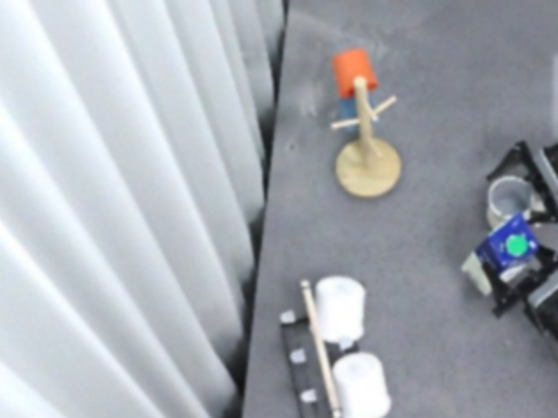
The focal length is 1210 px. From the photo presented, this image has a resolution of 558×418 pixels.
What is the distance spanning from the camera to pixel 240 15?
2235 millimetres

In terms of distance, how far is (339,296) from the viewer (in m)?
2.122

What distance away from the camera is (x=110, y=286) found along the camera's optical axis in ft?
4.751

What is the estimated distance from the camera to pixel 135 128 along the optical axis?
1536 mm

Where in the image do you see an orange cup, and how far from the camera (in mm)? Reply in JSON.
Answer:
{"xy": [356, 66], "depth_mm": 2143}

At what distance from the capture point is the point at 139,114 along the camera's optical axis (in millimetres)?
1516

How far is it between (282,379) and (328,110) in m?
0.564

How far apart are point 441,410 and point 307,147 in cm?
59.2

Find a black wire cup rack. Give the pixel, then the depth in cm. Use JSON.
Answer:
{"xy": [309, 301], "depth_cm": 211.4}

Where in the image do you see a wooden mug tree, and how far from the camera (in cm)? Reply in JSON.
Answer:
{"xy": [356, 169], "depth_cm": 238.2}

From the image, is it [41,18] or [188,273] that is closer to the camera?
[41,18]

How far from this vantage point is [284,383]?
2.245 m

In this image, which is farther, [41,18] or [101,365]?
[101,365]

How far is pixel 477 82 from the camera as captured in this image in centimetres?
244.8

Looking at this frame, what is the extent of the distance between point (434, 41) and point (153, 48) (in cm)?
102.3

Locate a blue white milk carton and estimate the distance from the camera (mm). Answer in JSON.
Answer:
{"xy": [503, 245], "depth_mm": 1992}

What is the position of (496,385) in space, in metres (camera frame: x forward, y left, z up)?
(2.200, -0.397, -0.321)

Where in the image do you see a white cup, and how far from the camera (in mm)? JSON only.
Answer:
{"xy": [367, 404], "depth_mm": 2078}

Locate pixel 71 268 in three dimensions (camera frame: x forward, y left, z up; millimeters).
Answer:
(1344, 227, -65)

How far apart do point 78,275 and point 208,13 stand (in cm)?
56.7

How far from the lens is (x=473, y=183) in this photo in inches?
92.97

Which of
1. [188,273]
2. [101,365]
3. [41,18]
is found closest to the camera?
[41,18]
